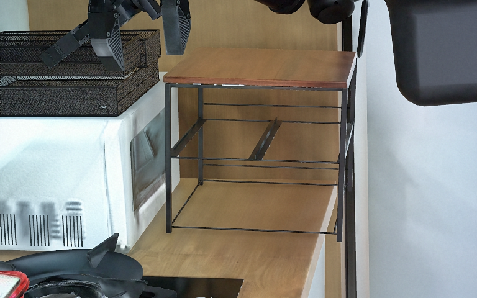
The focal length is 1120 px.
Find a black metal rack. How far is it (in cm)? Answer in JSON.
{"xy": [259, 153], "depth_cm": 186.4}
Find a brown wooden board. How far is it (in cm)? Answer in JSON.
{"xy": [253, 69], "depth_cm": 186.8}
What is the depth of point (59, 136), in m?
1.74
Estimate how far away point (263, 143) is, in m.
1.91
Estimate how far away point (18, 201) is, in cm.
177.7
